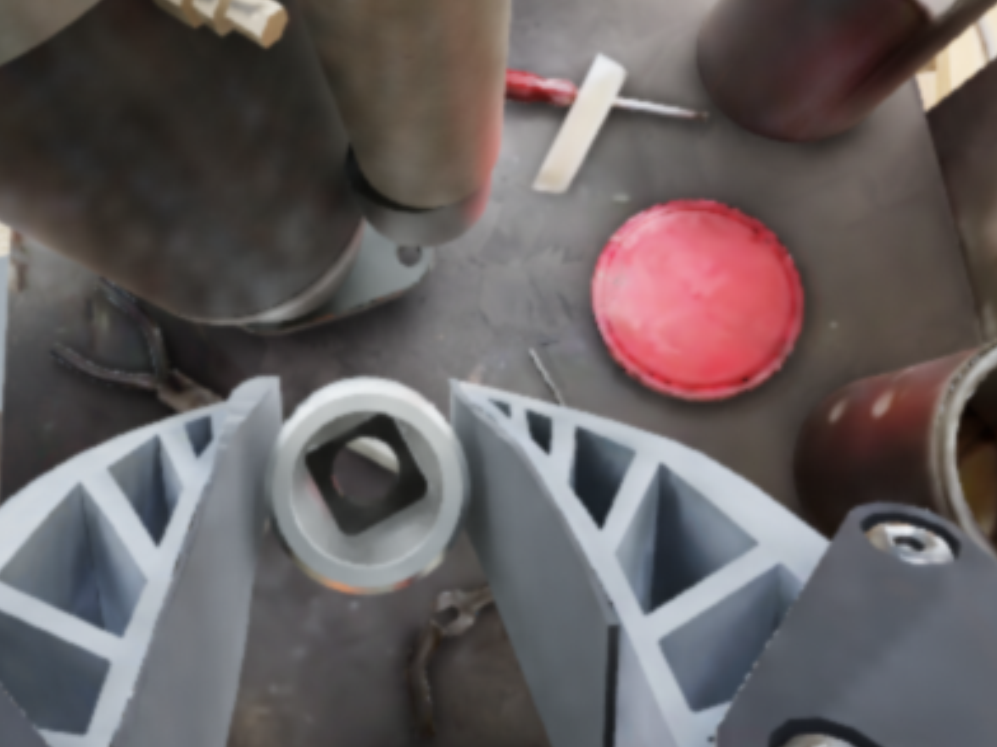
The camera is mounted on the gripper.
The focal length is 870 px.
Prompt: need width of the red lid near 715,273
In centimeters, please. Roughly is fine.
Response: Around 11 cm across.

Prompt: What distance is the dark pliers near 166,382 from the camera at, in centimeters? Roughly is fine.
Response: 49 cm, roughly.

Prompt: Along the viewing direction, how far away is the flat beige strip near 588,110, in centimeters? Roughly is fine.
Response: 50 cm, roughly.

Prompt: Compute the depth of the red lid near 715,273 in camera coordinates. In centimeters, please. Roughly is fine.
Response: It's roughly 48 cm from the lens.

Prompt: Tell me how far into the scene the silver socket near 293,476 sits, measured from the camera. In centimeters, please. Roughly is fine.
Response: Estimated at 10 cm.

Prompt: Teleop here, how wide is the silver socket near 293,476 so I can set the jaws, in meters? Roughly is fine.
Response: That'd be about 0.02 m.

